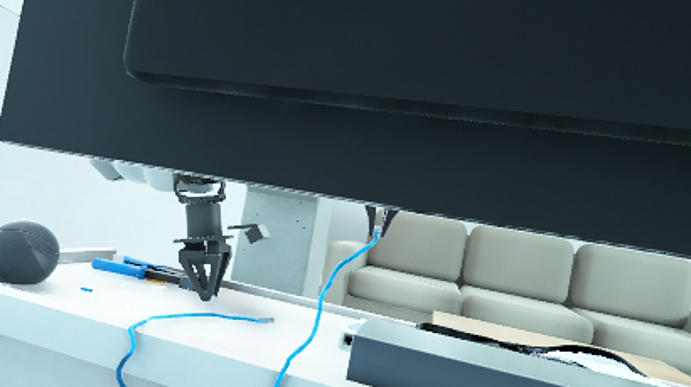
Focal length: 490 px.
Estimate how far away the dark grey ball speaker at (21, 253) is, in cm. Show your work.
Actual size ≈ 8.8 cm
Edges: (21, 220), (21, 283)
Size in pixels = 283 - 220 = 63 px
Depth = focal length * actual size / size in pixels = 490 * 8.8 / 63 = 68.4 cm
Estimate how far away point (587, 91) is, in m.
0.303
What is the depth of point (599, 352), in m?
0.752
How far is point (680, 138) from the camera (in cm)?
29.9
